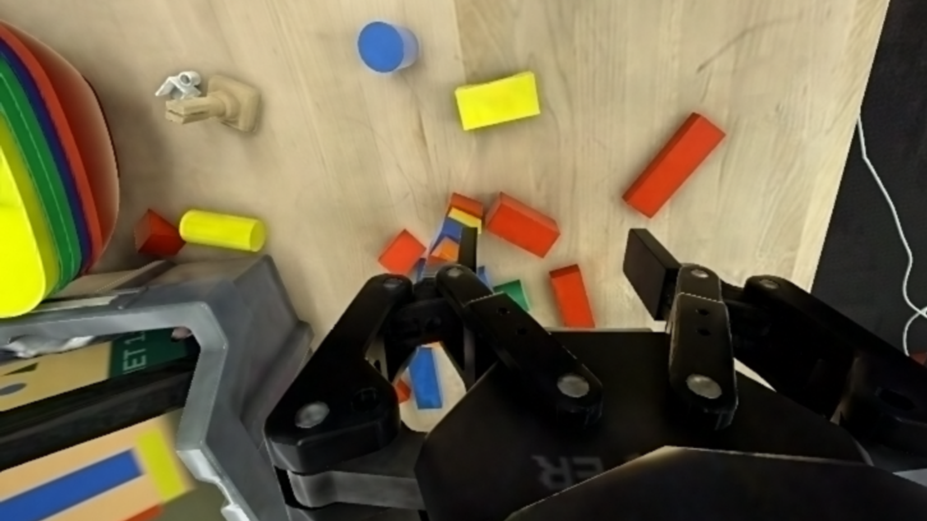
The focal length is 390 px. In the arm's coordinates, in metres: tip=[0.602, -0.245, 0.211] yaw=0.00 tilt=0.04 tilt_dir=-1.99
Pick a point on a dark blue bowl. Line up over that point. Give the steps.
Dark blue bowl: at (37, 106)
Spot straight below the gripper: (520, 145)
Gap right in the image ≈ -0.301 m
Gap up in the image ≈ 0.041 m
Image right, in the arm's axes = (cos(yaw), sin(yaw)) = (cos(0.00), sin(0.00)) = (1.000, 0.000)
Image up, in the arm's axes = (-sin(yaw), cos(yaw)) = (0.000, 1.000)
Move = gap right · image right + gap up · image up = -0.301 · (1.000, 0.000) + 0.041 · (0.000, 1.000) = (-0.301, 0.041) m
Target = tip + move = (0.602, -0.245) + (-0.301, 0.041) = (0.301, -0.204) m
Distance to move = √((-0.301)² + 0.041²) = 0.304 m
Lined up already (within 0.02 m)? 0.304 ≥ 0.02, so no
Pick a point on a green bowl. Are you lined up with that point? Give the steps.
Green bowl: at (33, 123)
Spot straight below the gripper: (520, 145)
Gap right in the image ≈ -0.301 m
Gap up in the image ≈ 0.033 m
Image right, in the arm's axes = (cos(yaw), sin(yaw)) = (cos(0.00), sin(0.00)) = (1.000, 0.000)
Image up, in the arm's axes = (-sin(yaw), cos(yaw)) = (0.000, 1.000)
Move = gap right · image right + gap up · image up = -0.301 · (1.000, 0.000) + 0.033 · (0.000, 1.000) = (-0.301, 0.033) m
Target = tip + move = (0.602, -0.245) + (-0.301, 0.033) = (0.301, -0.212) m
Distance to move = √((-0.301)² + 0.033²) = 0.303 m
Lined up (within 0.02 m)? 0.303 ≥ 0.02, so no
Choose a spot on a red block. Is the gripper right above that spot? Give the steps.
Red block: at (665, 173)
Spot straight below the gripper: (520, 145)
Gap right in the image ≈ 0.124 m
Gap up in the image ≈ -0.017 m
Image right, in the arm's axes = (cos(yaw), sin(yaw)) = (cos(0.00), sin(0.00)) = (1.000, 0.000)
Image up, in the arm's axes = (-sin(yaw), cos(yaw)) = (0.000, 1.000)
Move = gap right · image right + gap up · image up = 0.124 · (1.000, 0.000) + (-0.017) · (0.000, 1.000) = (0.124, -0.017) m
Target = tip + move = (0.602, -0.245) + (0.124, -0.017) = (0.726, -0.262) m
Distance to move = √(0.124² + (-0.017)²) = 0.125 m
Lined up (within 0.02 m)? 0.125 ≥ 0.02, so no
